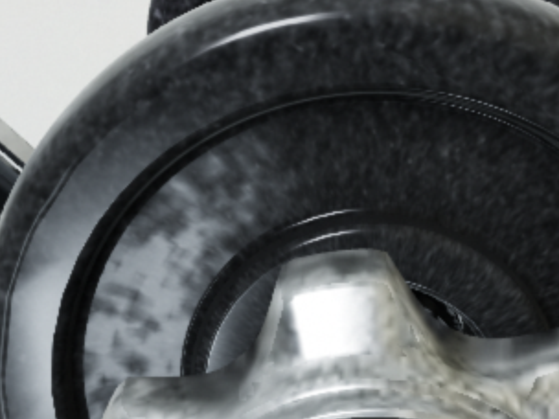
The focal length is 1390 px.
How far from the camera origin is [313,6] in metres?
0.143

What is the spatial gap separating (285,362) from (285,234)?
0.035m

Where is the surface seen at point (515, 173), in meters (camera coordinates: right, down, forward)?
(0.026, -0.004, 0.150)

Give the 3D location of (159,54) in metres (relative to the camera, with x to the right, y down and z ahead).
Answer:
(-0.013, -0.016, 0.146)

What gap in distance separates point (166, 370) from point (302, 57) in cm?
4.1

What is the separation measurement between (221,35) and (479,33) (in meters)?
0.026

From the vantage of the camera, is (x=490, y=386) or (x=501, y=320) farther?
(x=501, y=320)

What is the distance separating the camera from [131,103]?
0.480ft

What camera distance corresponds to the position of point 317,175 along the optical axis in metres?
0.151

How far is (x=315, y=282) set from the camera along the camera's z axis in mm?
120

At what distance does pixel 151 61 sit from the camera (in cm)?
14.6

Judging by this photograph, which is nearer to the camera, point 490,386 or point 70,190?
point 490,386

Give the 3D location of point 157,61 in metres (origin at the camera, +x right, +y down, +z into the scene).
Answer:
(-0.013, -0.015, 0.146)

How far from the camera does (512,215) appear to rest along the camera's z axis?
5.98 inches

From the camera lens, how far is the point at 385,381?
11.7 cm

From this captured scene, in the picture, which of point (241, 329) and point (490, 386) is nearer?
point (490, 386)

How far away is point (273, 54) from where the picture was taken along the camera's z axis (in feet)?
0.472

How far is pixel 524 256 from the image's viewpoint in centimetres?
15.4

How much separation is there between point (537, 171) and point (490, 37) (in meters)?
0.017

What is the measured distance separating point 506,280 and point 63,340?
0.164ft
